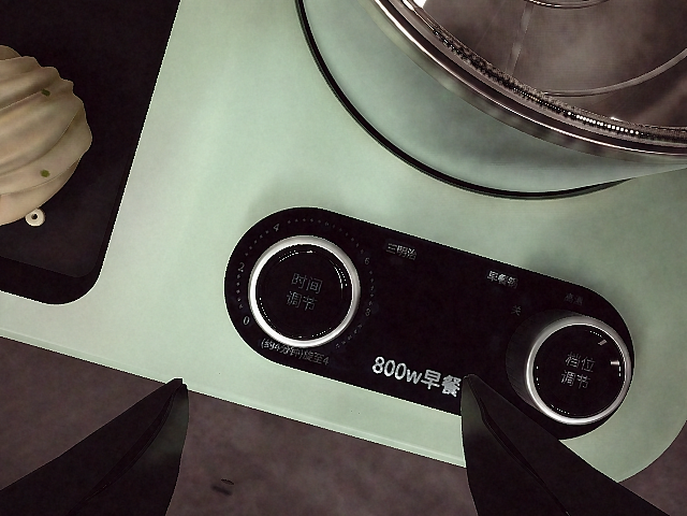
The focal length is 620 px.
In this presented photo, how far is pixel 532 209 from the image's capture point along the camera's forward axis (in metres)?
0.201

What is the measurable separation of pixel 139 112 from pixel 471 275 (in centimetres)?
12.3

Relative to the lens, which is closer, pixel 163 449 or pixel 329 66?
pixel 163 449

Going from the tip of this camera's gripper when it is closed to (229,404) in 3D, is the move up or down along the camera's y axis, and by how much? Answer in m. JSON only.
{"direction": "down", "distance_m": 0.030}

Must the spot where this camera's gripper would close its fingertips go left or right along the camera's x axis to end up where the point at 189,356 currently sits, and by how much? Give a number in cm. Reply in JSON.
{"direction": "left", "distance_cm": 4.5}

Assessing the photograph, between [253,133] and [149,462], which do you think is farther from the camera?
[253,133]

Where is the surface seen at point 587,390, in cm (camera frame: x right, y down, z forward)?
(7.3, 4.0, 18.5)

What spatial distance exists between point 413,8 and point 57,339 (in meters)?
0.152

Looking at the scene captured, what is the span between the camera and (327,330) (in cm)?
17.9

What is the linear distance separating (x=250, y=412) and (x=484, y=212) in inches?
5.01

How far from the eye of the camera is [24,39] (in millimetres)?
205

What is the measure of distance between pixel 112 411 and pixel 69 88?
131 mm

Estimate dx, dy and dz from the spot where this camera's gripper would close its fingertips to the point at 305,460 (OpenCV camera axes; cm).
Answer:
(-1.2, 5.4, 12.7)

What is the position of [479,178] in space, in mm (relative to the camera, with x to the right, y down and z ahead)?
(41, -24, 189)

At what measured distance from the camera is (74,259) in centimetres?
20.7

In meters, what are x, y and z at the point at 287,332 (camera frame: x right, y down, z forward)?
(-0.016, 0.021, 0.178)

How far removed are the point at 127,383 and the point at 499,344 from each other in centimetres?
15.0

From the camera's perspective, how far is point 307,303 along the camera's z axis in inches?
7.05

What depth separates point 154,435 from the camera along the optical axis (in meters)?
0.106

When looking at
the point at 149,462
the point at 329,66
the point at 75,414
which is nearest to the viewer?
the point at 149,462

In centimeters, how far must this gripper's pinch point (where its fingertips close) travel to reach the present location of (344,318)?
5.1

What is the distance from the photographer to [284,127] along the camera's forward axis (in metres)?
0.198

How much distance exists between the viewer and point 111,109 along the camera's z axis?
20.6 cm

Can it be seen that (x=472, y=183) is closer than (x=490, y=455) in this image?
No

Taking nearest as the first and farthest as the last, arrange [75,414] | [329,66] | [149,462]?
[149,462], [329,66], [75,414]

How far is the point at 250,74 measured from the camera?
0.197 m

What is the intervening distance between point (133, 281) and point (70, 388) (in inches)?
3.35
